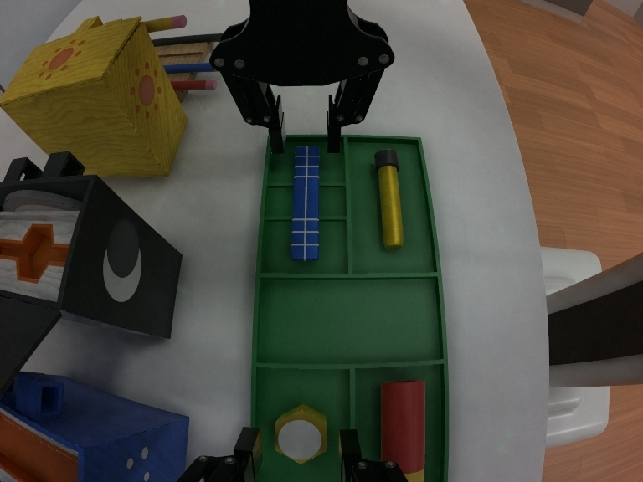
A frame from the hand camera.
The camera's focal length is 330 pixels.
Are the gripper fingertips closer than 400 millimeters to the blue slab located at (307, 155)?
yep
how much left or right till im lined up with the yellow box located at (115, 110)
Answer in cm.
10.6 centimeters to the left
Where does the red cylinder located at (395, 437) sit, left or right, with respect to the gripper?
right
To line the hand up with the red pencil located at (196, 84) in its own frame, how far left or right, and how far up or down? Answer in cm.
9.1 centimeters to the left and 21.9 centimeters up
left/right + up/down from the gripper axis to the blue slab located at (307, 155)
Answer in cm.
0.1 centimeters to the right and 15.0 centimeters up
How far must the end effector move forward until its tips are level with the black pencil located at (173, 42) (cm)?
13.1 centimeters
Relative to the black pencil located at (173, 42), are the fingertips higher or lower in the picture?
lower
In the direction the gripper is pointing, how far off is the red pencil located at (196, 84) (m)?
0.104 meters
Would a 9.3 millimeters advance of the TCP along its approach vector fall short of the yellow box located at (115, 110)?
yep
